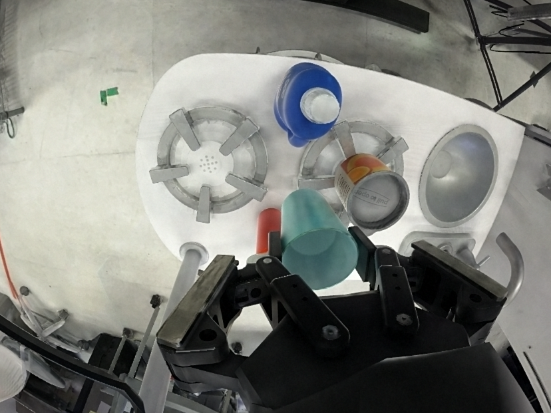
Which object has the greater depth, the gray sink bowl located at (x=452, y=168) or the grey faucet spout located at (x=512, y=252)?
[a] the gray sink bowl
[b] the grey faucet spout
[a] the gray sink bowl

Estimate the extra distance from the camera to point (x=337, y=257) compared with point (x=484, y=368).
[a] 142 millimetres
[b] 295 millimetres
[c] 68 millimetres
[d] 613 millimetres
[a] 142 millimetres

Based on this photo, what's the distance between point (x=528, y=183) and point (x=337, y=257)?
[a] 192 millimetres
[b] 770 millimetres
[c] 385 millimetres
[d] 1540 millimetres
[c] 385 millimetres

How far from the camera would you say point (x=361, y=179) is?
[a] 129 millimetres
[b] 221 millimetres
[b] 221 millimetres

What distance is point (x=150, y=374) from the camera at?
[a] 178 millimetres
[b] 358 millimetres
[a] 178 millimetres

Along the viewing direction, how far away is point (x=528, y=183)?
[a] 1104 millimetres
[b] 133 millimetres
[c] 546 millimetres
[d] 270 millimetres
[d] 270 millimetres

As seen in the photo, which lies farther from the camera: point (x=353, y=314) or point (x=192, y=199)?
[a] point (x=192, y=199)
[b] point (x=353, y=314)
[a] point (x=192, y=199)

